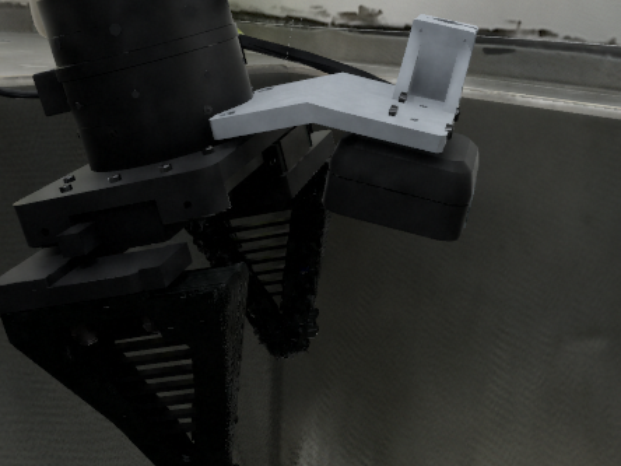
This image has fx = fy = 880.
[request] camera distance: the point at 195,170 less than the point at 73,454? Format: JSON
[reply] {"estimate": true}
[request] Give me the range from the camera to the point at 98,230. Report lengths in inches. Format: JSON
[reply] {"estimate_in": 10.0}
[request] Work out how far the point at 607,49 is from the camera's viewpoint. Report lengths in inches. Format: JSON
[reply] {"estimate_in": 19.2}
